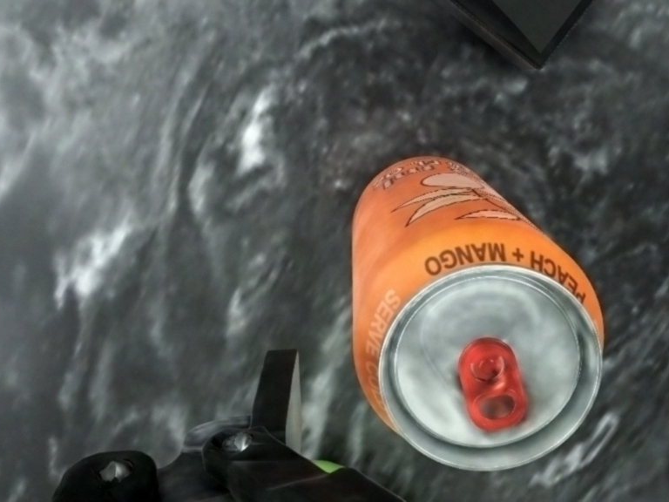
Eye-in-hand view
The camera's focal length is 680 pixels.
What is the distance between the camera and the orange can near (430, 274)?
I'd estimate 16.4 centimeters.

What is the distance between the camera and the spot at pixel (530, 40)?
I'd estimate 26.5 centimeters.

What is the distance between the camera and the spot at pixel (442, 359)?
I'd estimate 16.8 centimeters.

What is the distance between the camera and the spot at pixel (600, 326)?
I'd estimate 17.3 centimeters.

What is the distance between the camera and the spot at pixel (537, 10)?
I'd estimate 26.2 centimeters.

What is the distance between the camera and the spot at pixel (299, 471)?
I'd estimate 10.1 centimeters.

